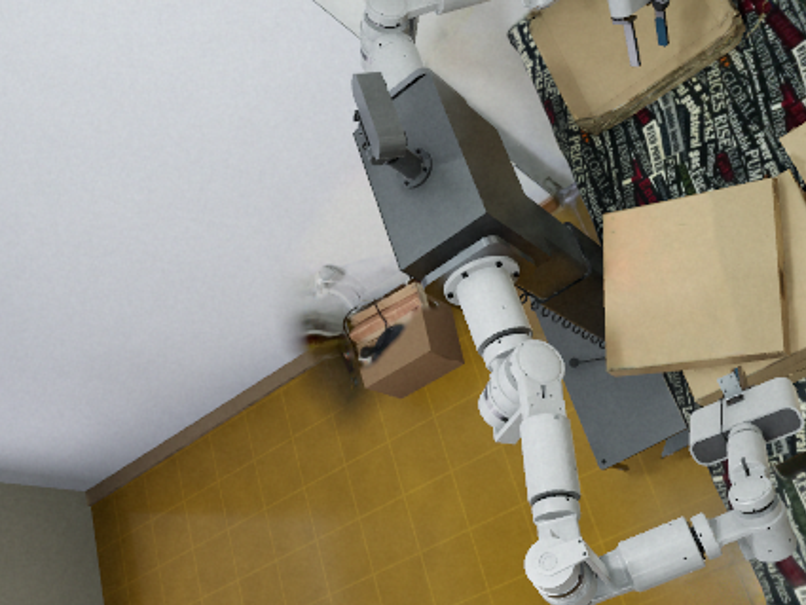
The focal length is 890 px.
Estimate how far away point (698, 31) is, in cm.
187.7
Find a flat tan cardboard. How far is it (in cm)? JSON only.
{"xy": [723, 38], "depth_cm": 184.0}
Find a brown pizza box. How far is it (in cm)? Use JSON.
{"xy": [683, 294], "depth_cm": 161.3}
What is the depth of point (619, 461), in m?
2.360
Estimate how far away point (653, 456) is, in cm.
260.2
